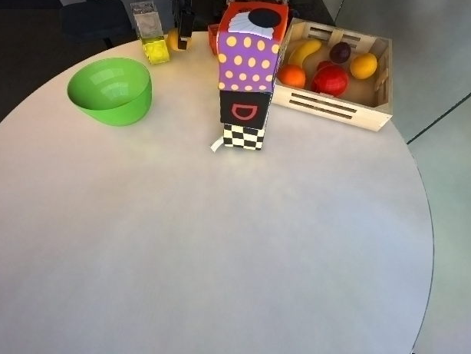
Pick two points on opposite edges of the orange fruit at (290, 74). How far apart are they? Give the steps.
Real span ~ 5.0 cm
Edges: (288, 85), (294, 63)
Span in pixels = sqrt((294 - 288)**2 + (85 - 63)**2) = 23 px
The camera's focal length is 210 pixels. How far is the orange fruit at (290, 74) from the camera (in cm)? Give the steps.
Distance from the camera = focal length * real span / span in pixels = 210 * 5.0 / 23 = 45.7 cm
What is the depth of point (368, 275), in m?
0.342
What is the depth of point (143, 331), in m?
0.296
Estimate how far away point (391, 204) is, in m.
0.402
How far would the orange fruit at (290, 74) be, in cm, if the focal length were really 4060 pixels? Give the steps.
Distance from the camera = focal length * real span / span in pixels = 4060 * 5.0 / 23 = 882.6 cm
